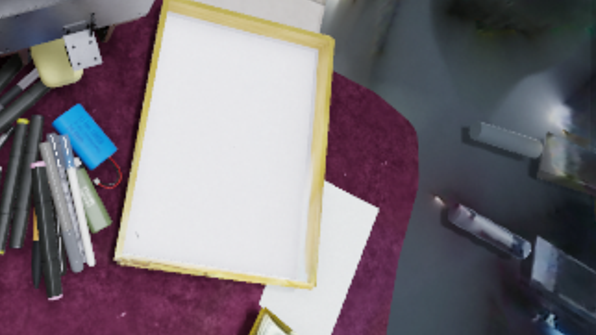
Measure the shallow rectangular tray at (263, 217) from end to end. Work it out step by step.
Real size: about 31.4 cm
Endpoints: (214, 277), (249, 14)
Size in the image = sqrt((249 - 214)^2 + (277 - 14)^2) = 265 px
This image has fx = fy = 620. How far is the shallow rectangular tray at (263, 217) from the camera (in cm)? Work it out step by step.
Distance from the camera = focal length * real size / size in the image = 620 * 31.4 / 265 = 73.5 cm
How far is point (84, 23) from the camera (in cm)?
54.9
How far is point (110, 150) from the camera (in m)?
0.68
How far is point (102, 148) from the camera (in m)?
0.68
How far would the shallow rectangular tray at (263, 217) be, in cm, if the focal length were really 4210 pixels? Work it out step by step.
Distance from the camera = focal length * real size / size in the image = 4210 * 31.4 / 265 = 498.8 cm
